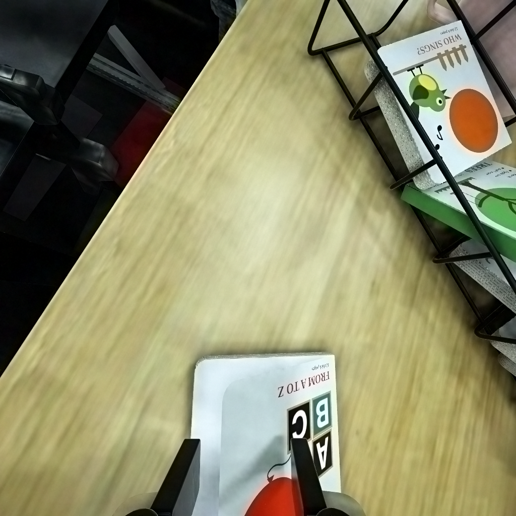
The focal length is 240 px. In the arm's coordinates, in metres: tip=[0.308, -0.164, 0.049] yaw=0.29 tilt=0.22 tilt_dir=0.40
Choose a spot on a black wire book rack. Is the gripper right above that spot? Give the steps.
Black wire book rack: at (472, 215)
Going straight down, the gripper lands at: (235, 425)
Error right in the image ≈ 0.139 m
Error up in the image ≈ 0.122 m
Image right, in the arm's axes = (cos(yaw), sin(yaw)) = (cos(0.29), sin(0.29)) = (0.958, 0.286)
Image up, in the arm's axes = (-sin(yaw), cos(yaw)) = (-0.286, 0.958)
Move = error right × image right + error up × image up = 0.139 × (0.958, 0.286) + 0.122 × (-0.286, 0.958) = (0.098, 0.157) m
New position = tip + move = (0.308, -0.164) + (0.098, 0.157) = (0.406, -0.007) m
Distance to move = √(0.098² + 0.157²) = 0.185 m
Lined up (within 0.02 m)? 0.185 ≥ 0.02, so no
